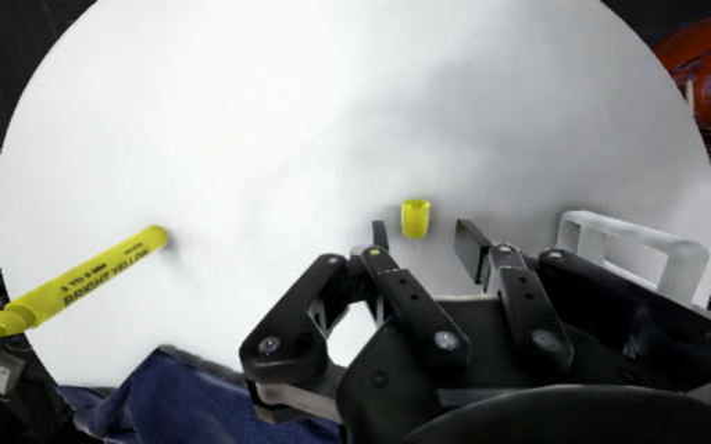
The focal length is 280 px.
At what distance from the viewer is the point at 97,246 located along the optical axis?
225 mm

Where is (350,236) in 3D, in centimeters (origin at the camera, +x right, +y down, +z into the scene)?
(-0.4, 1.1, 21.4)

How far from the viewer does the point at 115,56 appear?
6.85 inches

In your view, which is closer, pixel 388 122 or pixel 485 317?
pixel 485 317

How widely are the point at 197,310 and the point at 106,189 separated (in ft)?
0.39

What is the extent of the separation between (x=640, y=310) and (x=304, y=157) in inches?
7.02

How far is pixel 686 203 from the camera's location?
0.643ft

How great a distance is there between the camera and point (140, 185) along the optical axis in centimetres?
20.5

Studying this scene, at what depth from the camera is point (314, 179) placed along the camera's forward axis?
19.9 cm

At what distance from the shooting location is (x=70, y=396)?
0.29 meters

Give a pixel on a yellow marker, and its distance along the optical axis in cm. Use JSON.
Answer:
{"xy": [89, 272], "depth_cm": 15.8}

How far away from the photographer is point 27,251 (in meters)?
0.23

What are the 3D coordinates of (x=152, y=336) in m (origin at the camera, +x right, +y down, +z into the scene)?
(-0.189, 0.106, 0.259)

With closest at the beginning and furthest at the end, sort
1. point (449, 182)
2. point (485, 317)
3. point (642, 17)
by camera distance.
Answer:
1. point (485, 317)
2. point (449, 182)
3. point (642, 17)

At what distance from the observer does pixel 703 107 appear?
0.65 m

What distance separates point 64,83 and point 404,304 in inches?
9.96

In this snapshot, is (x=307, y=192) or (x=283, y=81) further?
(x=307, y=192)

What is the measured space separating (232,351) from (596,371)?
0.27 metres
